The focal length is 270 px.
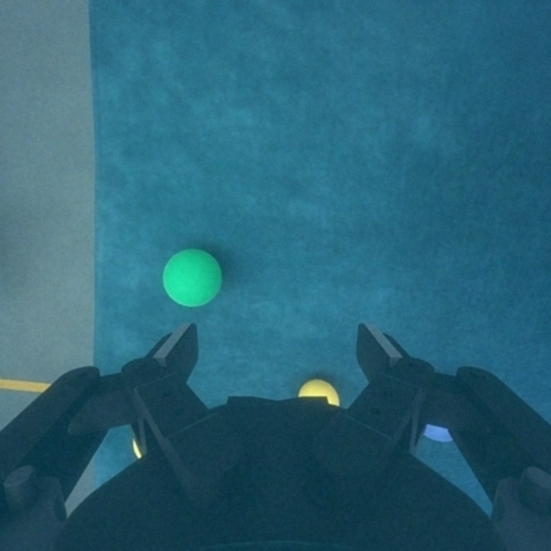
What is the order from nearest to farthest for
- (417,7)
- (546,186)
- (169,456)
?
(169,456), (417,7), (546,186)

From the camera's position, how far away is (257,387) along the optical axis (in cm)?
36.8

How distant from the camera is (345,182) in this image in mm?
311

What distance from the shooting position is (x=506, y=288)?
1.109 feet

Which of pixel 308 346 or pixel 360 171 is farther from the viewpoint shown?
pixel 308 346

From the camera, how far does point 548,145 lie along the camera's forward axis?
0.30 m

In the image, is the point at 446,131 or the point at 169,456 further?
the point at 446,131

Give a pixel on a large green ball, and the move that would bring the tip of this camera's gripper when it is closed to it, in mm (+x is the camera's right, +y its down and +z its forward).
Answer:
(201,272), offset (-77, -36, 126)

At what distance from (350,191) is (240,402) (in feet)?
0.93

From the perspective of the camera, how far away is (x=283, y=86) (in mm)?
290

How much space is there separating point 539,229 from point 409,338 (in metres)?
0.20

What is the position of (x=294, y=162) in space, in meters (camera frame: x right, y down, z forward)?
(0.021, -0.127, 0.307)

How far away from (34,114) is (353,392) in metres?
1.32

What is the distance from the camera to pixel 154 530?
0.05 m

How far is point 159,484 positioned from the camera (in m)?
0.06

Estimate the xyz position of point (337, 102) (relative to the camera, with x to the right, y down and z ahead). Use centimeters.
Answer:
(6.7, -18.6, 29.4)

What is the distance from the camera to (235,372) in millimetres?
363

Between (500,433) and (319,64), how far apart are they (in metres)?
0.34
